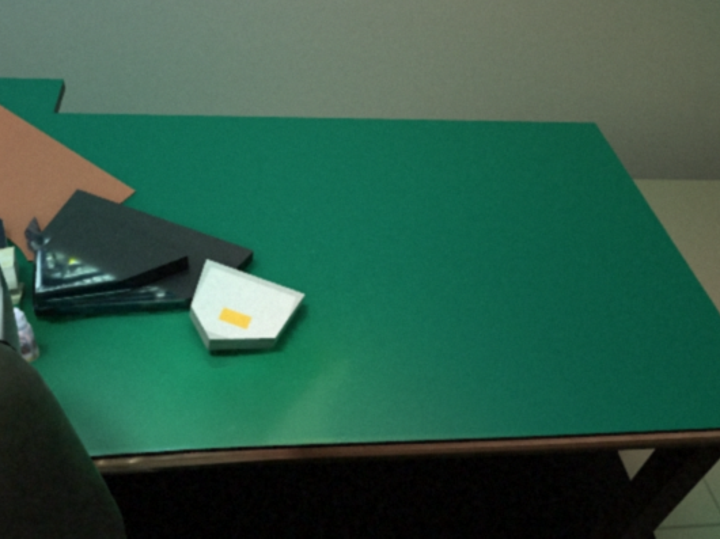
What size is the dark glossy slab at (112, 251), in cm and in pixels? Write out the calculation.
True size ≈ 14.0 cm
Endpoints: (36, 265), (160, 243)
Apparent size = √((160 - 36)² + (265 - 243)²) = 126 px
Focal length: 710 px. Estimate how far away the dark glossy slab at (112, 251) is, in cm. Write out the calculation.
Depth = focal length × true size / apparent size = 710 × 14.0 / 126 = 78.9 cm
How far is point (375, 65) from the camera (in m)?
2.02
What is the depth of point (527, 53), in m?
2.04
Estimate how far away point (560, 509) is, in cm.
151.3
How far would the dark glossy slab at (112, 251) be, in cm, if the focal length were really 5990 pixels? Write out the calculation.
Depth = focal length × true size / apparent size = 5990 × 14.0 / 126 = 665.6 cm
